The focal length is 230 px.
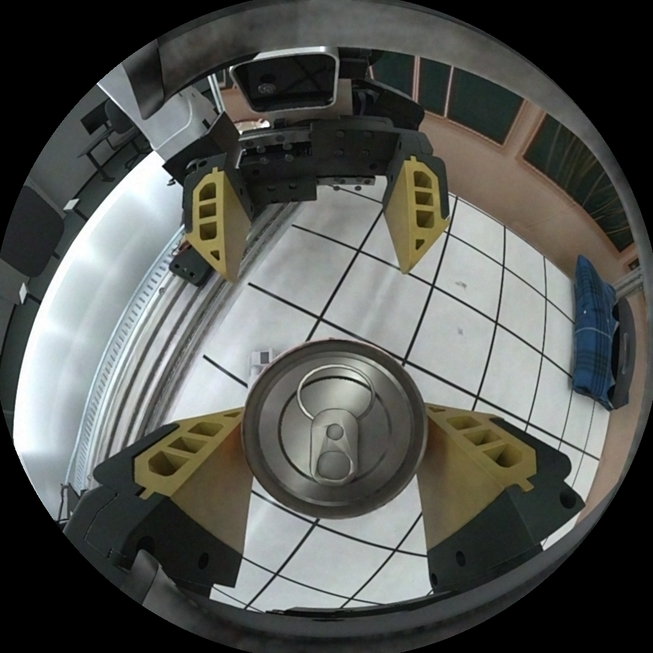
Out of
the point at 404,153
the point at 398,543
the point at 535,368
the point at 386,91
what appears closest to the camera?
the point at 404,153

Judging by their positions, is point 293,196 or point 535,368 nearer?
point 293,196

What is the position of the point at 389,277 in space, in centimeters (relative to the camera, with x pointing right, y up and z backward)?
(7.3, 5.8, -25.8)

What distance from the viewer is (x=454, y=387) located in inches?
8.56

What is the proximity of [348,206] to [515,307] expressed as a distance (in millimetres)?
276

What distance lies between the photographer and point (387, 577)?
147 mm

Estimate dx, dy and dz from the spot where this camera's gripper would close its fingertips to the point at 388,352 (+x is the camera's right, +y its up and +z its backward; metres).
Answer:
(0.061, 0.012, -0.137)

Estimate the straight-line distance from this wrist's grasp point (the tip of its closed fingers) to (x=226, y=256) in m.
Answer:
0.095

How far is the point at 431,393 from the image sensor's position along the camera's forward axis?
217mm

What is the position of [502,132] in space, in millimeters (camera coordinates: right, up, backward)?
(288, 317, -201)

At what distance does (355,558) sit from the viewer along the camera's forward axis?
0.525 feet

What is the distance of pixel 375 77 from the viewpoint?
8.62 inches

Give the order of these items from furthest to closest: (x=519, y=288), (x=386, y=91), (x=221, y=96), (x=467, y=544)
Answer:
1. (x=221, y=96)
2. (x=519, y=288)
3. (x=386, y=91)
4. (x=467, y=544)

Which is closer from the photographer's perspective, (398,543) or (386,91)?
(386,91)

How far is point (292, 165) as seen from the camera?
12.6 cm

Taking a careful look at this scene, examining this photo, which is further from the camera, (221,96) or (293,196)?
(221,96)

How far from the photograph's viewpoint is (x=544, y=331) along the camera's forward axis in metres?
0.232

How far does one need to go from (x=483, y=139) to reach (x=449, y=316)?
0.331 m

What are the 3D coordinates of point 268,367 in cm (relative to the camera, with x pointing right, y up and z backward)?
(-1.7, -1.2, -6.5)

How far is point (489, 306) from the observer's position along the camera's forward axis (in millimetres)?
245

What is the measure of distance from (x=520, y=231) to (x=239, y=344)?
568mm

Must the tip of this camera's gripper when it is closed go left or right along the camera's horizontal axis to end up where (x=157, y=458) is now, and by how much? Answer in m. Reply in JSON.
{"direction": "left", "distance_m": 0.050}

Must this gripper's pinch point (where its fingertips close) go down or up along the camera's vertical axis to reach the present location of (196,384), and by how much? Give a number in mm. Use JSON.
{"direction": "down", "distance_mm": 26}

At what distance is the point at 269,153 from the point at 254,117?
49.2cm

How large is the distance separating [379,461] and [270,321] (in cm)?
20.6

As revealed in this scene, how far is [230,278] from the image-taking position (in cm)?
11.5

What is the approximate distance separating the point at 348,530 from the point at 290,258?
31.6 cm
